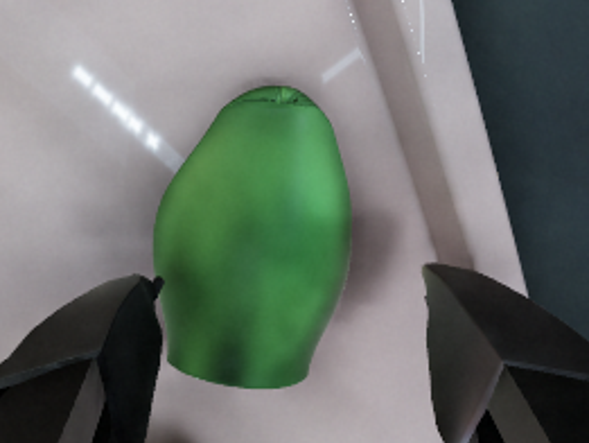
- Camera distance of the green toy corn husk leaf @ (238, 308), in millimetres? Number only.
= 121
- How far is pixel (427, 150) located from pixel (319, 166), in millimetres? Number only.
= 17
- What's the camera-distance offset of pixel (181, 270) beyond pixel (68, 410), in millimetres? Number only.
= 38
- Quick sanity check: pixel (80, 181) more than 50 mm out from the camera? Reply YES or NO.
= YES
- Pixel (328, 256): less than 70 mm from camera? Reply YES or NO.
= NO
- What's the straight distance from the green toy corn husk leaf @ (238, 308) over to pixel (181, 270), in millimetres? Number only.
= 11
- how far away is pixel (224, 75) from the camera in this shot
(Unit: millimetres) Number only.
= 112
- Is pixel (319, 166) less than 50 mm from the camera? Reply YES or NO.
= NO
